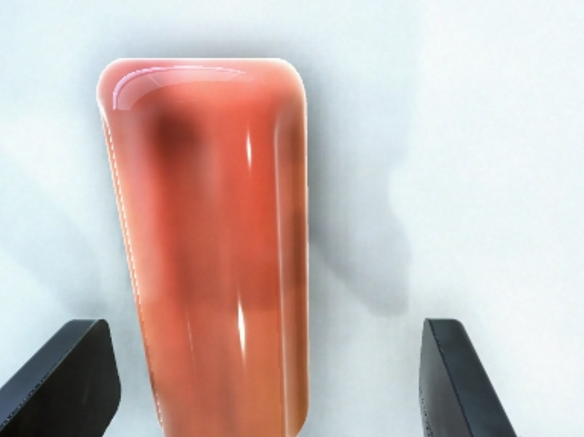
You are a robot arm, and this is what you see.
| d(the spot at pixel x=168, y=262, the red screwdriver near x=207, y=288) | 0.007 m |
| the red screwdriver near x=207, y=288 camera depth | 0.061 m |
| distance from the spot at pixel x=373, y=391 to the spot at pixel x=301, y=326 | 0.042 m |
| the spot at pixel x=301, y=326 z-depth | 0.074 m |
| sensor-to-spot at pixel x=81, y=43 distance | 0.079 m |
